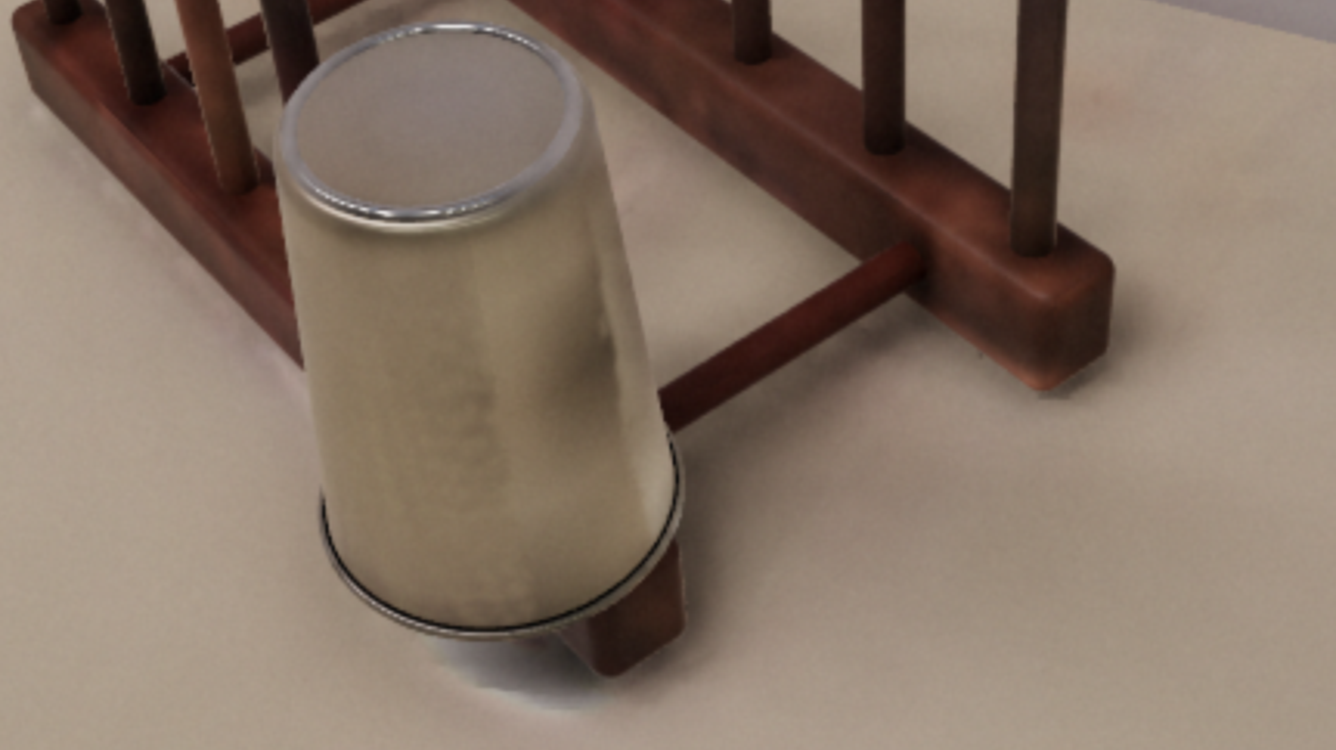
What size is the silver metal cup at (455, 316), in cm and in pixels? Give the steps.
True size ≈ 9.8 cm
Edge pixels: (385, 31), (535, 634)
Size in the image = √((535 − 385)² + (634 − 31)²) = 621 px
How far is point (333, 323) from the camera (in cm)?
33.8
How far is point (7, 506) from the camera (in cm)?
43.8
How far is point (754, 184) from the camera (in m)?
0.477
